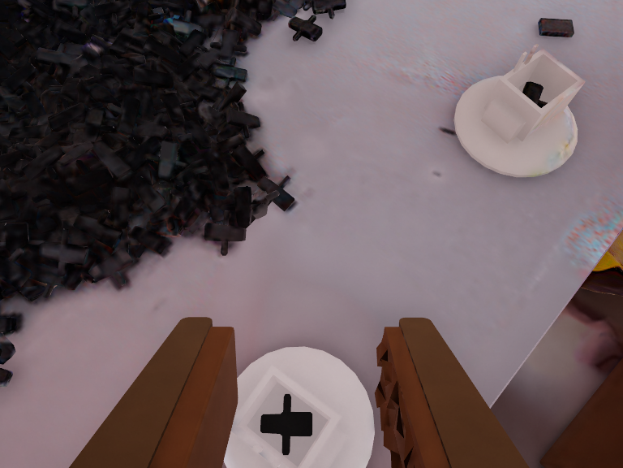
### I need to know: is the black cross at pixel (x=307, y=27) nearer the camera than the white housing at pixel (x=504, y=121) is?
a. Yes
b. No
b. No

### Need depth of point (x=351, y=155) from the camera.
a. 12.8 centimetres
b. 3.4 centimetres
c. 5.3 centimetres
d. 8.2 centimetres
a. 12.8 centimetres

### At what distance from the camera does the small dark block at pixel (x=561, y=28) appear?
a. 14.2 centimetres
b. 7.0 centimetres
a. 14.2 centimetres

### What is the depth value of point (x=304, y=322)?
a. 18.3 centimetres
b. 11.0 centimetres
b. 11.0 centimetres

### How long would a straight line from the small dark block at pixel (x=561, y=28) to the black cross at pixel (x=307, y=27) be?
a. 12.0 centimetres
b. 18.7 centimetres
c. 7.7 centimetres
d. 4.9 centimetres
c. 7.7 centimetres

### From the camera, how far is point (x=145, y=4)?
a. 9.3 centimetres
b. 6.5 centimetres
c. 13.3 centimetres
c. 13.3 centimetres

